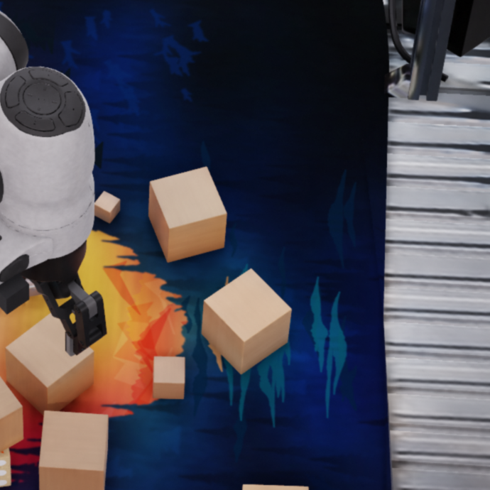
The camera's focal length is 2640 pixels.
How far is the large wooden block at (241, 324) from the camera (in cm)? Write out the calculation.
Real span ≈ 8.2 cm
Endpoints: (216, 349), (275, 292)
Span in pixels = √((275 − 216)² + (349 − 292)²) = 82 px
Distance from the camera = focal length × real span / span in pixels = 2640 × 8.2 / 82 = 264.0 cm
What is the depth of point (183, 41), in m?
2.756
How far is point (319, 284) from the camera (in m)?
2.581
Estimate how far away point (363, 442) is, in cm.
247.9
